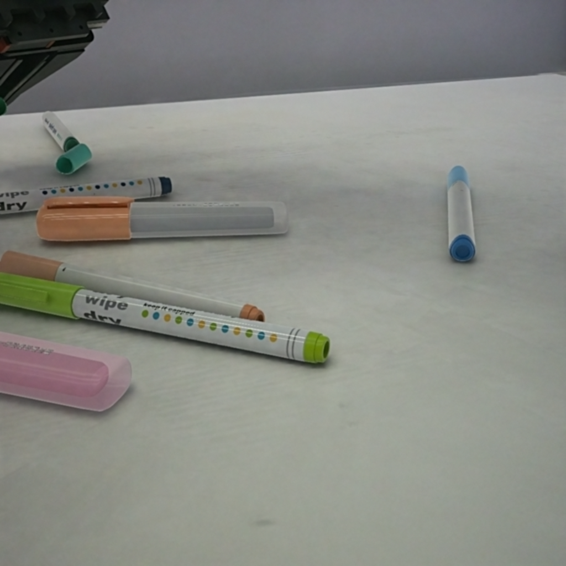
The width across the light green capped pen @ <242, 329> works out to 11 millimeters.
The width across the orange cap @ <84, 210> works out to 22 millimeters.
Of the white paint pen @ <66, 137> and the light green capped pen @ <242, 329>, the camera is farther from the white paint pen.
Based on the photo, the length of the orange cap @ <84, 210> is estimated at 43 millimeters.
